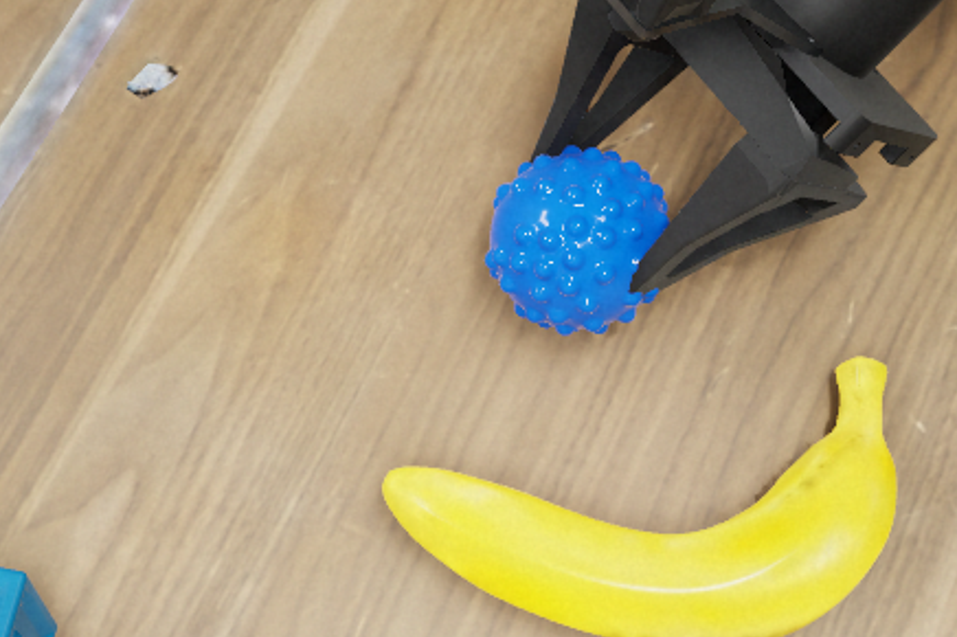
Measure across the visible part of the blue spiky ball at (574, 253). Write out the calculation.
True size ≈ 6.2 cm
Edges: (562, 336), (591, 147)
Size in the image = √((591 - 562)² + (336 - 147)²) = 191 px
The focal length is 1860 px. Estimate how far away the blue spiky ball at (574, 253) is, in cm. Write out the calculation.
Distance = focal length · true size / size in the image = 1860 · 6.2 / 191 = 60.4 cm
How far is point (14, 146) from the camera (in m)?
0.69
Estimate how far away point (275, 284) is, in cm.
66.0
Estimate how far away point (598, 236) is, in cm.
58.4
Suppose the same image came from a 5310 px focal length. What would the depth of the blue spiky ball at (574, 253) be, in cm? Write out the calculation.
Distance = focal length · true size / size in the image = 5310 · 6.2 / 191 = 172.4 cm
